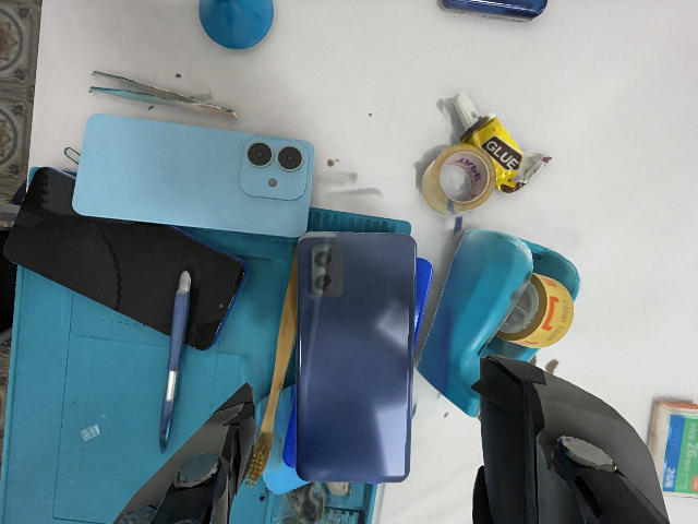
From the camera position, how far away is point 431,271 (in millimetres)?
138

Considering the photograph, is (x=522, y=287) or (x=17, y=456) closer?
(x=522, y=287)

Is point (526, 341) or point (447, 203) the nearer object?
point (526, 341)

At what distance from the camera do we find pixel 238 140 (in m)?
0.15

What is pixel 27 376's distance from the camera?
16.0 cm

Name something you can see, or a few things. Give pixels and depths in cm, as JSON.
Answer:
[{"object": "black screen phone", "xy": [149, 274], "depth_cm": 14.8}, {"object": "dark blue phone", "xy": [343, 284], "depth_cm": 12.7}, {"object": "yellow glue tube", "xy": [510, 173], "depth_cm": 15.0}, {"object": "blue tape dispenser", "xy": [531, 307], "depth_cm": 10.3}, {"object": "light blue back cover", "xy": [195, 192], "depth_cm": 14.7}, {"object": "metal tweezers", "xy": [196, 105], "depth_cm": 14.7}]

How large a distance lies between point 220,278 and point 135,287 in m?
0.06

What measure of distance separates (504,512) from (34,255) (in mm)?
301

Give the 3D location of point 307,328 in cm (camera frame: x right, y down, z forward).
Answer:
(-2.7, 4.2, 12.8)

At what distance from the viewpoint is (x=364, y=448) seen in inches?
5.15

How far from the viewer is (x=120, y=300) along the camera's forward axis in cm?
14.9

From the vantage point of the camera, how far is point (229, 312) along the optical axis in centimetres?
15.4

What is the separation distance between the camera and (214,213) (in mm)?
147

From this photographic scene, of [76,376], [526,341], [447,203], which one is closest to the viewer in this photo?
[526,341]

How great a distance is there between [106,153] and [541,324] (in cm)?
29.1

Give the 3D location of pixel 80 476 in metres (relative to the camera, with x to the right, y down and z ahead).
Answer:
(-0.217, 0.173, 0.163)

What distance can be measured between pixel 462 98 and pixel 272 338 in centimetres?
22.4

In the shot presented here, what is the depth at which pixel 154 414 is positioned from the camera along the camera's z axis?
0.16 metres
